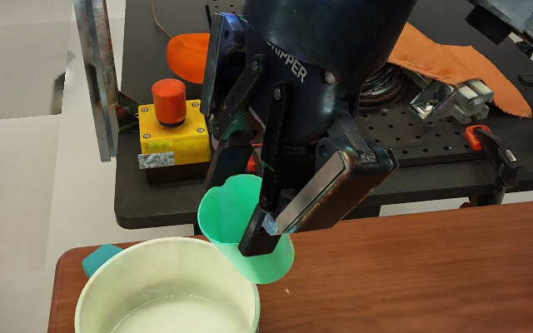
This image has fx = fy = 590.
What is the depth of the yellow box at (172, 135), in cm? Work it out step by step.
Real span ≈ 11.3 cm
Edge pixels: (166, 79), (177, 181)
Span in pixels = sqrt((177 - 166)^2 + (181 - 79)^2) = 103 px
Distance from the camera = focal length * real span / span in pixels = 590 * 11.3 / 103 = 64.7 cm
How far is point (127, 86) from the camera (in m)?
0.80
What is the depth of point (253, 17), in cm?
26.1
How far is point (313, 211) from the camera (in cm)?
27.3
